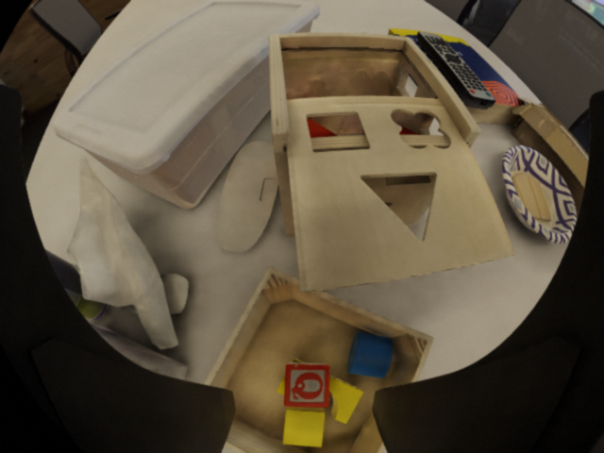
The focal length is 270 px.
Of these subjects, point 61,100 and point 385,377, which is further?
point 61,100

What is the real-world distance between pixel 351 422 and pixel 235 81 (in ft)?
1.027

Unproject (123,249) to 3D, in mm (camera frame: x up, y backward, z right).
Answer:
(-19, -194, -150)

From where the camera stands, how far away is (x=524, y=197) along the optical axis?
0.281m

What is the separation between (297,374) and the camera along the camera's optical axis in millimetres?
159

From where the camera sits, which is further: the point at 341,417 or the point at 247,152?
the point at 247,152

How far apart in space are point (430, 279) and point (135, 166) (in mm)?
280

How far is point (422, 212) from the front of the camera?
25.1 centimetres

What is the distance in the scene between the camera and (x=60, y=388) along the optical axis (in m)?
0.021

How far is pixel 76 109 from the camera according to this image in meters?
0.210

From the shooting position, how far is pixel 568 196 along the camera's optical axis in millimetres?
257

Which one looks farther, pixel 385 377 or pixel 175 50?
pixel 175 50

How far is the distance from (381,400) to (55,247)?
411mm

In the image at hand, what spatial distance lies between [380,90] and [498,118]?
0.837 ft

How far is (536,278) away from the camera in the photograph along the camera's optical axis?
0.243 metres

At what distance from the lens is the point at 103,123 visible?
0.605 ft

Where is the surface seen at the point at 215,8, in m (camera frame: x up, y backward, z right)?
(0.339, -0.313, -0.134)
